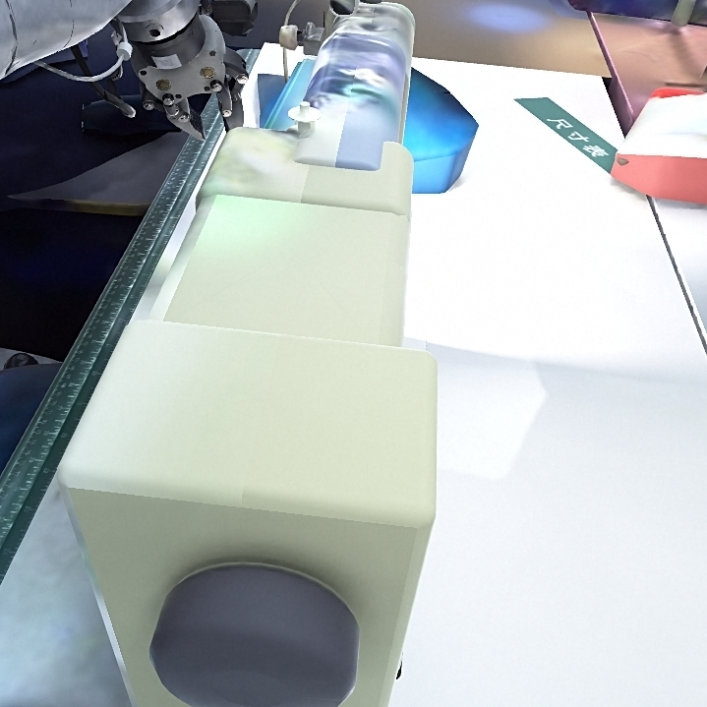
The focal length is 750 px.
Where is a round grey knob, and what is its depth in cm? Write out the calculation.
Pixel: (290, 662)
Endpoints: (156, 626), (357, 660)
Span in pixels = √((357 − 156)² + (660 − 626)²) = 204 px
Physical span ≈ 6.5 cm
Depth = focal length × physical span / span in pixels = 750 × 6.5 / 204 = 23.9 cm
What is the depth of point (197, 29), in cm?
59.3
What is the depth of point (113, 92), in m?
0.605
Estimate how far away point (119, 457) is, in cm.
23.5
